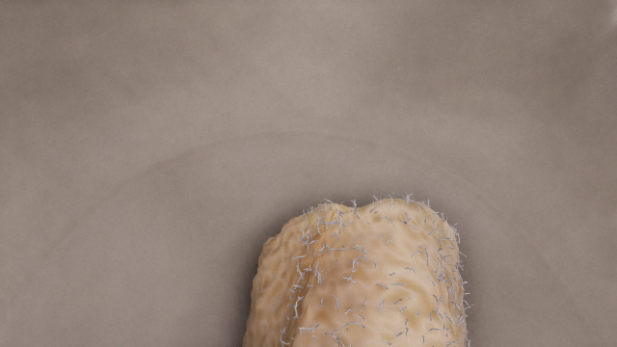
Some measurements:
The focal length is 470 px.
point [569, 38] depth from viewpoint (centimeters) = 14.0
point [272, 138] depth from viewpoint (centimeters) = 16.1
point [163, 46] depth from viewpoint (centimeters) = 15.3
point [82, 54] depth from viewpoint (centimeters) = 14.6
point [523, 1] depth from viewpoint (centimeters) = 13.9
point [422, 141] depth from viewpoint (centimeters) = 15.8
